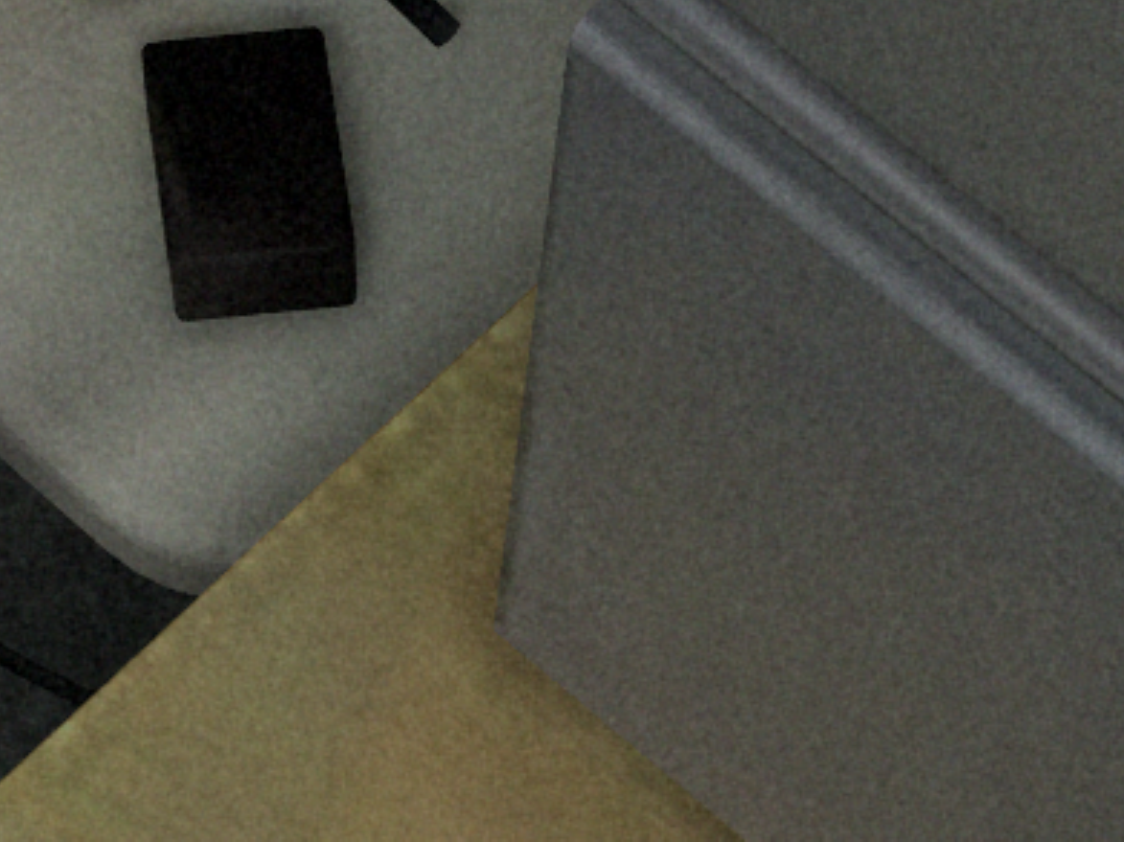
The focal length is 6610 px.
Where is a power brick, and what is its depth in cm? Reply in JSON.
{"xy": [208, 93], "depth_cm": 160.5}
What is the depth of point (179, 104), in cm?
160.3
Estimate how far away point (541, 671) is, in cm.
138.9
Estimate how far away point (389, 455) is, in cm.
141.0
